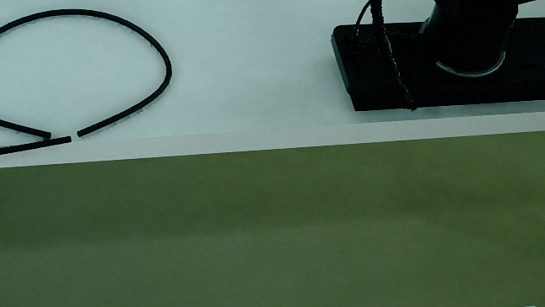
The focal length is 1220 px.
**what is distance of the black cable seen at (69,138) to the camera**
89.8 cm

**Give the depth of the point at (86,157) relative to the camera.**
92.1 cm

**depth from camera for the point at (131,64)**
96.0 cm

**Tell me the distance from the viewpoint to the point at (525,97).**
99.9 cm

**What's the z-distance of the point at (91,16) from the camera?**
98.7 cm

**What distance is the point at (261,141) from the camera at?**
95.1 cm

